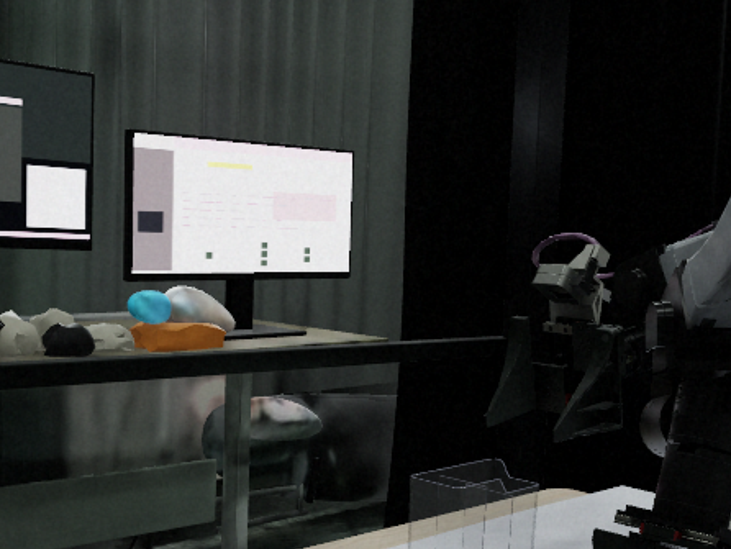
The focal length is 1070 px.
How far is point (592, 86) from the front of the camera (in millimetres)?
2212

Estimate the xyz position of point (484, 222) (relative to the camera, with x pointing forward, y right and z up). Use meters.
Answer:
(2.307, 0.254, 0.111)

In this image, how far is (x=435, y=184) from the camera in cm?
218.8

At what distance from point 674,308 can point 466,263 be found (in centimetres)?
144.3

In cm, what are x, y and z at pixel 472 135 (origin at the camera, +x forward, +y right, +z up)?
(227.1, 22.5, 29.0)

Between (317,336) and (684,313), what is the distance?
148.3cm

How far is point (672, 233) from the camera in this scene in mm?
2114

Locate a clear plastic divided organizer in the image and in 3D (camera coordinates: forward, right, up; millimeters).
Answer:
(469, 510), at (957, 94, -213)

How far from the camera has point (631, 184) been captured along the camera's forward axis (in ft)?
7.204

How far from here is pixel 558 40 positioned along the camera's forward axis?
2179mm

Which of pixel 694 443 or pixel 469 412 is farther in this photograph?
pixel 469 412

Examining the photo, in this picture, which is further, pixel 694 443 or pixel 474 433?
pixel 474 433

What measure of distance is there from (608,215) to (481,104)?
0.356 m

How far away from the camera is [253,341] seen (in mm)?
2112

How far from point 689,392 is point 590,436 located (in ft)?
4.891

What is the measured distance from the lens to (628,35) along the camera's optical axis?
2.188 metres

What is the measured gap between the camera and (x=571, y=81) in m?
2.237
